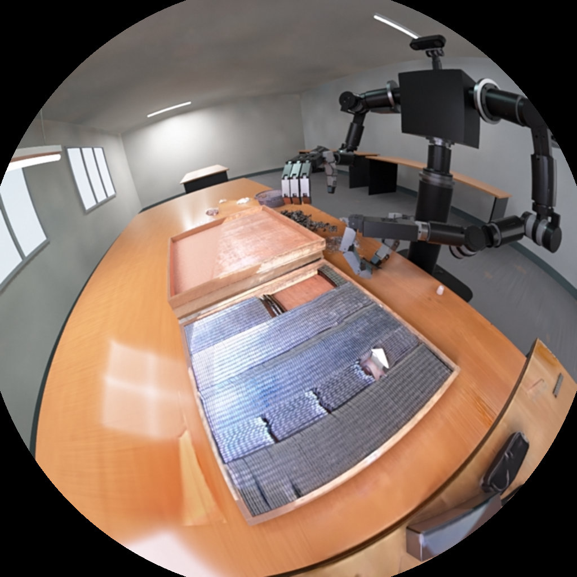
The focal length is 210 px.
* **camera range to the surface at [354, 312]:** 16 inches
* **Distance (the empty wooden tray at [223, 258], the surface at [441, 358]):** 21 inches
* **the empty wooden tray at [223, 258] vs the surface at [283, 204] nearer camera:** the empty wooden tray at [223, 258]
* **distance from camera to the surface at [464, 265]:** 65 inches
